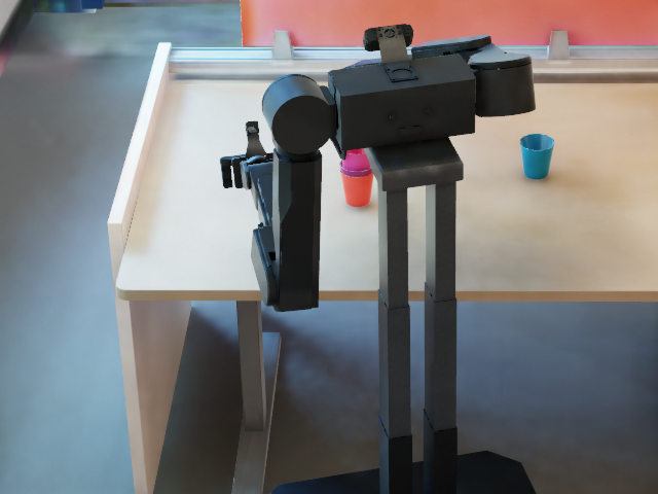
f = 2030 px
The camera is separated from the red plastic cup seen at (356, 188) by 4.5 m.
In the comparison between the blue plastic cup seen at (533, 162) and the point at (221, 306), the closer to the camera is the blue plastic cup seen at (533, 162).
The depth of the point at (147, 448) is 4.8 m.
